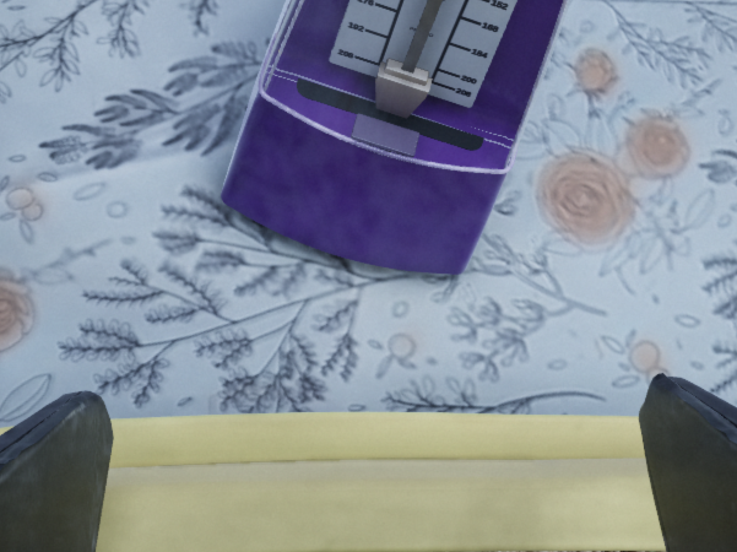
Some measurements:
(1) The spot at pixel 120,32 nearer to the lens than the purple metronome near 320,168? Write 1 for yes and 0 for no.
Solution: 0
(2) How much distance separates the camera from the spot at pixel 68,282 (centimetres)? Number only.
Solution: 32.6
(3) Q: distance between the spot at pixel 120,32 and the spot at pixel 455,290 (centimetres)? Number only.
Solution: 15.6
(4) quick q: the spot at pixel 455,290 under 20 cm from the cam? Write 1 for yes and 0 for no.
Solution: 0
